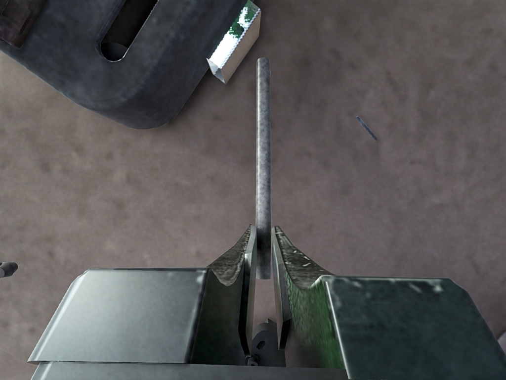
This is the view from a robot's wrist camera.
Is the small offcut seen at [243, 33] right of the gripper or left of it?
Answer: left
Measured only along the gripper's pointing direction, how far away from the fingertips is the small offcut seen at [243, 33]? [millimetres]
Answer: 115
